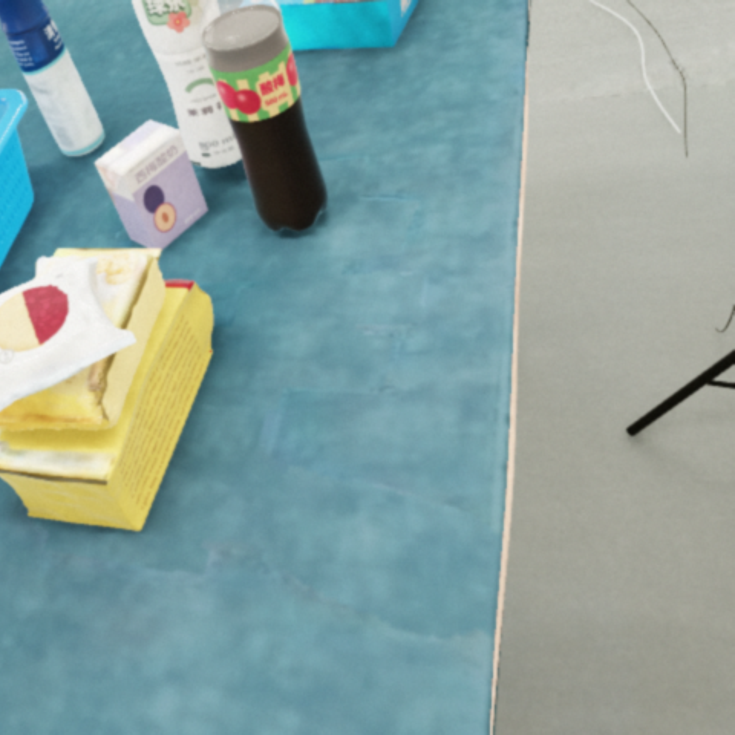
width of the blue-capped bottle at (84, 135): 1.9in
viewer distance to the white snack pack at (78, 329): 20.2in
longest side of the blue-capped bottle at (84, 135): 5.2in
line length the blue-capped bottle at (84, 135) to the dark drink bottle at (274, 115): 12.1in
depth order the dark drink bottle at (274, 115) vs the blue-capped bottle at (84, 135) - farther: The blue-capped bottle
